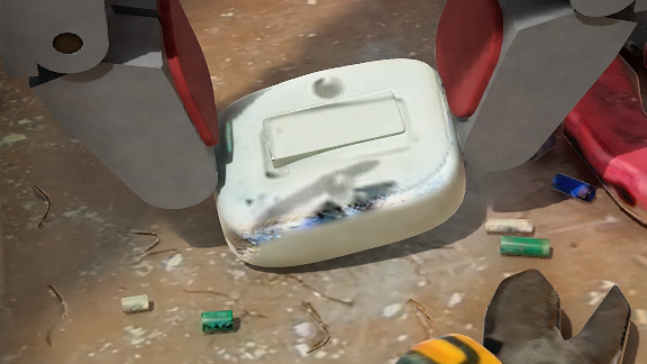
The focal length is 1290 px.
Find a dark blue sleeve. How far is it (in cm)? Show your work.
Pixel: (562, 185)
Endpoints: (552, 179), (595, 195)
Size in the image = sqrt((595 - 552)^2 + (195 - 179)^2) = 46 px
True size ≈ 1.2 cm
Distance = focal length * true size / size in the image = 1290 * 1.2 / 46 = 33.7 cm
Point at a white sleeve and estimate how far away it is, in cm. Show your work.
Pixel: (519, 224)
Endpoints: (485, 225), (532, 226)
Size in the image = sqrt((532 - 485)^2 + (226 - 225)^2) = 47 px
True size ≈ 1.2 cm
Distance = focal length * true size / size in the image = 1290 * 1.2 / 47 = 32.9 cm
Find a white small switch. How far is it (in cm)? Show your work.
Pixel: (353, 179)
Endpoints: (312, 73), (357, 251)
Size in the image = sqrt((357 - 312)^2 + (251 - 73)^2) = 184 px
True size ≈ 4.4 cm
Distance = focal length * true size / size in the image = 1290 * 4.4 / 184 = 30.8 cm
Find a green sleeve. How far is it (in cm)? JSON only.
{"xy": [219, 320], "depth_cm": 29.8}
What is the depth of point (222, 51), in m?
0.406
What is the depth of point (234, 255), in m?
0.324
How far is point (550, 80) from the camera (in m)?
0.290
